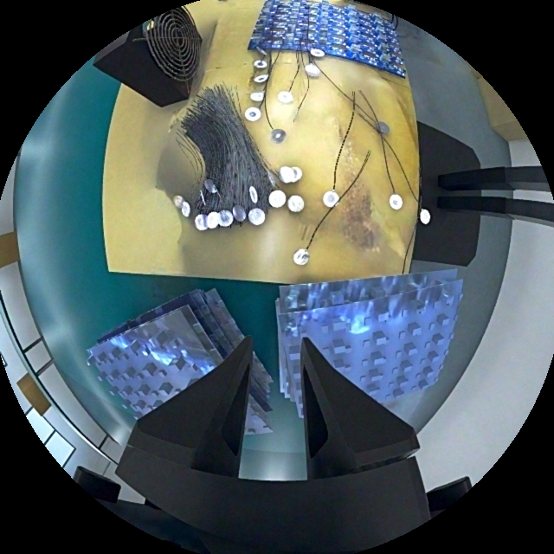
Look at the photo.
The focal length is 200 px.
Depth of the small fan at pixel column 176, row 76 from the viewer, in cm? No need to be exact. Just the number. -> 13
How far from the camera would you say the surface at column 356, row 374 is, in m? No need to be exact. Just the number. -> 0.18
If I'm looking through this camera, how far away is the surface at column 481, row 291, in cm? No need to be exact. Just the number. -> 92
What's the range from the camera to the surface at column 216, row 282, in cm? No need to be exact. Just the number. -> 21
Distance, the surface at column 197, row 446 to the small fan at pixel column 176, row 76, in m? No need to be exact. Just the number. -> 0.31
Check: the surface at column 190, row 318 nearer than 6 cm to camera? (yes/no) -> No
